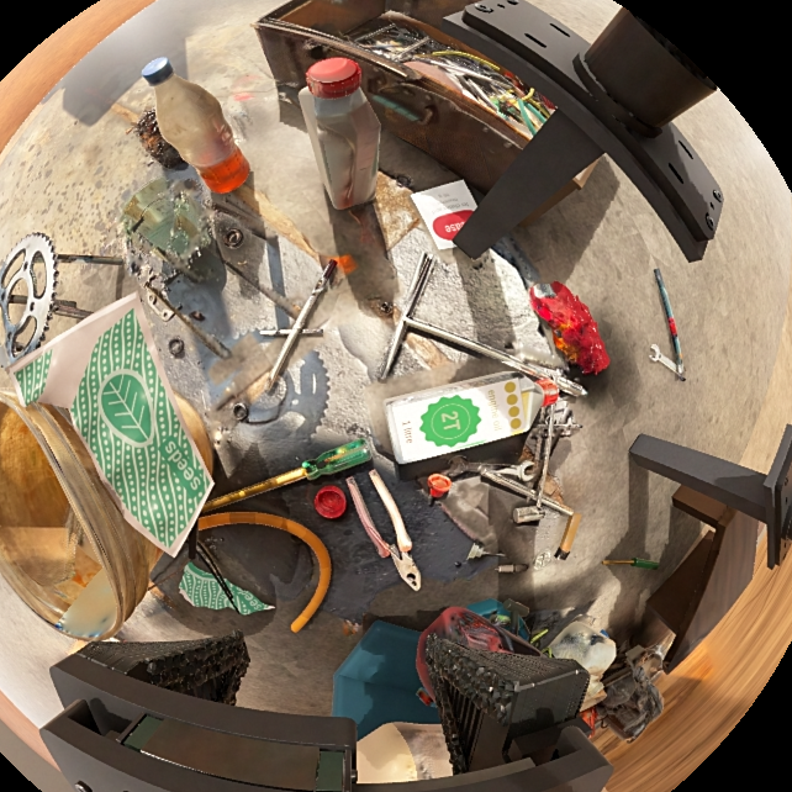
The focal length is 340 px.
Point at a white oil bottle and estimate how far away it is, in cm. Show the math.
Position in the image: (468, 406)
Opposite edges: (458, 382), (474, 445)
Size in pixels = √((474 - 458)² + (445 - 382)²) = 65 px
True size ≈ 7.9 cm
Depth = focal length × true size / size in pixels = 340 × 7.9 / 65 = 41.3 cm
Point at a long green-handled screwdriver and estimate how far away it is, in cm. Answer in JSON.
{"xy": [350, 452], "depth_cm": 42.5}
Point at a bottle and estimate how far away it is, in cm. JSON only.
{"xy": [202, 112], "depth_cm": 22.5}
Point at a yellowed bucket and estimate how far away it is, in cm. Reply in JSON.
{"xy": [54, 491], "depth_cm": 32.7}
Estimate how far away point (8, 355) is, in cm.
25.3
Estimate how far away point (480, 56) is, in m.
0.339
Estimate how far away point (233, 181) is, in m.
0.371
